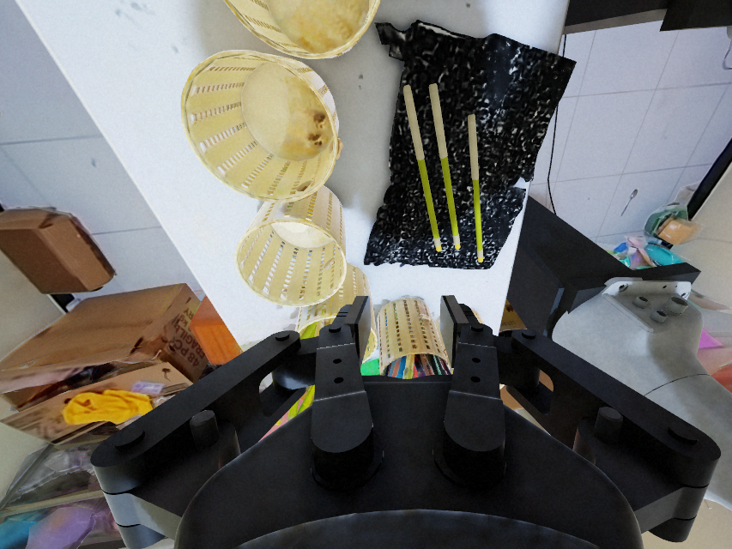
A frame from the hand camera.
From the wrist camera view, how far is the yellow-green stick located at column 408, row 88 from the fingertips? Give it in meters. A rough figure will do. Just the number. 0.20
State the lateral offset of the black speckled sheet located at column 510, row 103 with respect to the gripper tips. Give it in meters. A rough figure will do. right: 0.10
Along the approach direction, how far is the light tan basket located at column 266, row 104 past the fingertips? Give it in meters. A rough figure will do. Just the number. 0.13
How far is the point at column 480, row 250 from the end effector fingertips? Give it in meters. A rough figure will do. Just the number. 0.23
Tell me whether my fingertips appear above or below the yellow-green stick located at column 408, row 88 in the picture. below
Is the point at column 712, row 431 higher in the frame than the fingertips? no
